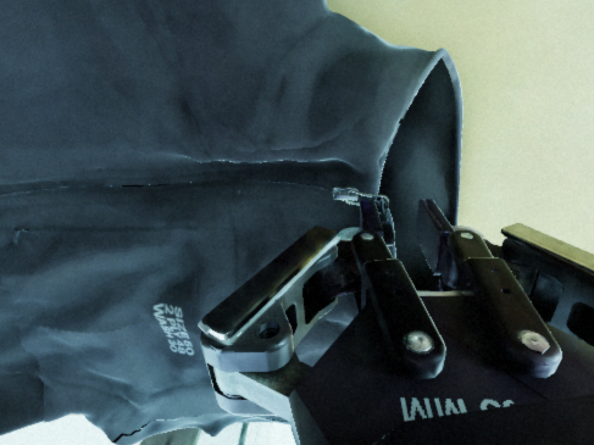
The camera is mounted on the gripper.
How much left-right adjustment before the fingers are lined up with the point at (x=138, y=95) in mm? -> 136 mm left
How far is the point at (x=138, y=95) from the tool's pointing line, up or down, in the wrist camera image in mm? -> 55 mm up
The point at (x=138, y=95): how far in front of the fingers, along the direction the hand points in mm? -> 33 mm
